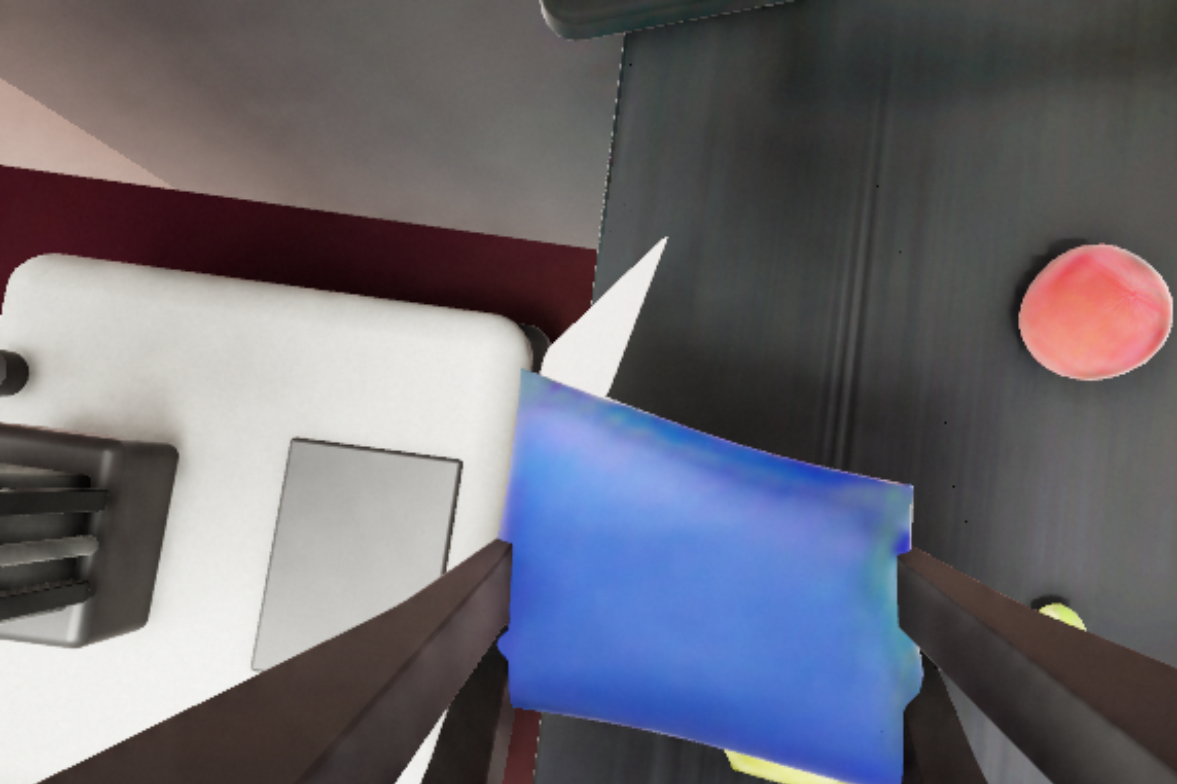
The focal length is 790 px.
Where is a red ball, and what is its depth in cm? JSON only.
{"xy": [1108, 284], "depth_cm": 18.3}
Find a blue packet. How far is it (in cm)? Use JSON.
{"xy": [678, 610], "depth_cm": 10.6}
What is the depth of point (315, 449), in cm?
67.8
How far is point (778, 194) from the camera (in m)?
0.211
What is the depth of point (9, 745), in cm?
65.8
